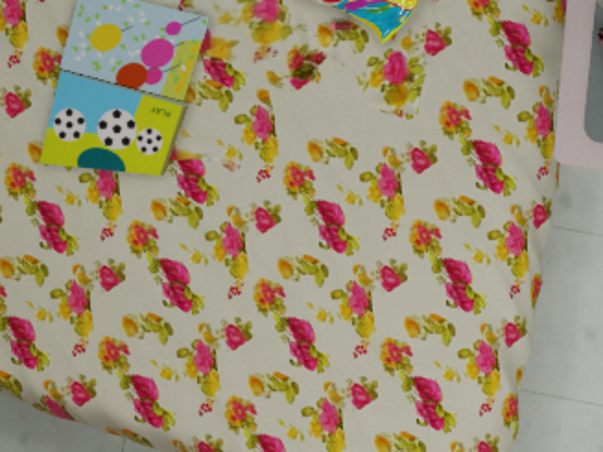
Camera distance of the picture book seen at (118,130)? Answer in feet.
Approximately 15.5 feet.
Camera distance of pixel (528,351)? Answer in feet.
Approximately 15.4 feet.
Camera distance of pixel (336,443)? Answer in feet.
Approximately 15.3 feet.
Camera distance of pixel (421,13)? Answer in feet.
Approximately 15.2 feet.
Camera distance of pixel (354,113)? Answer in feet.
Approximately 15.4 feet.
